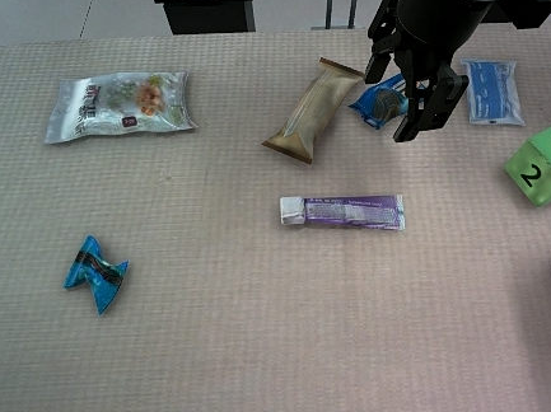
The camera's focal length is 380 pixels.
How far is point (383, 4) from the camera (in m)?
0.40
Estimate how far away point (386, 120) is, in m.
0.55
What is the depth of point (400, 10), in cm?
34.3
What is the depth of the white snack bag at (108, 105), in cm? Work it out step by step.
True span ≈ 19.4 cm
Edges: (52, 111), (184, 98)
Apparent span = √((184 − 52)² + (111 − 98)²) = 133 px
Depth = focal length × true span ÷ apparent span = 380 × 19.4 ÷ 133 = 55.4 cm
